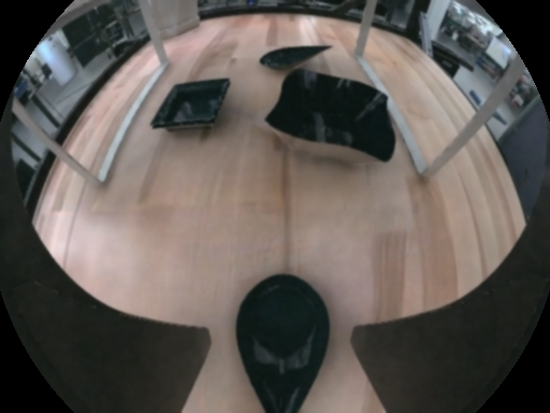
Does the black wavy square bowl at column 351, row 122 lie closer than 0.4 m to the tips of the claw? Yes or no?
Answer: yes
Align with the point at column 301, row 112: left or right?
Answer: right
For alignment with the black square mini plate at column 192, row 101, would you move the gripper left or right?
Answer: left
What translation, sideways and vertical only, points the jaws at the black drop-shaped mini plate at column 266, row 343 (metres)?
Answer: 0.008 m to the left, 0.014 m down
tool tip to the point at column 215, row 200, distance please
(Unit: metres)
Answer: about 0.096 m
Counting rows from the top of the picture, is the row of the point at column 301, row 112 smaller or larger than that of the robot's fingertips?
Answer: smaller
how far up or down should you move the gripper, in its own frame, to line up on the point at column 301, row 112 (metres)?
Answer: 0.140 m up
